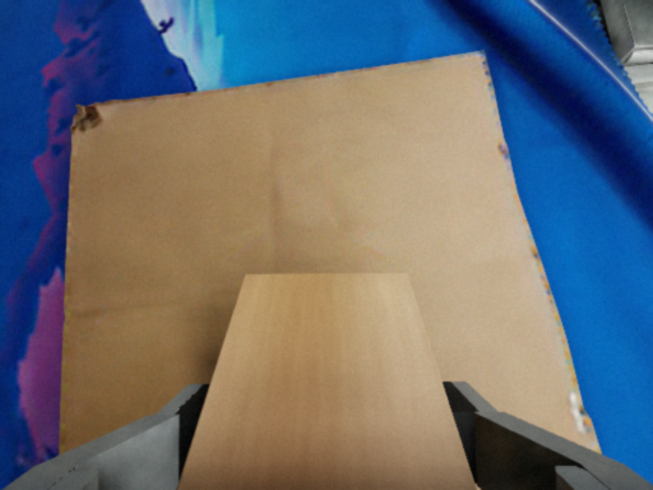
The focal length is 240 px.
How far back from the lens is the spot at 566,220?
Approx. 159 millimeters.
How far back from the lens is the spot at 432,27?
Approx. 187 millimeters.
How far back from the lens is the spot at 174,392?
Approx. 136 millimeters.
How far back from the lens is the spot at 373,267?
Approx. 147 millimeters.
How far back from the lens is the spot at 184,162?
Approx. 160 millimeters.
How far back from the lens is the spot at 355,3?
Approx. 192 millimeters.
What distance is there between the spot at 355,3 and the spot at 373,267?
Approx. 212 millimeters.
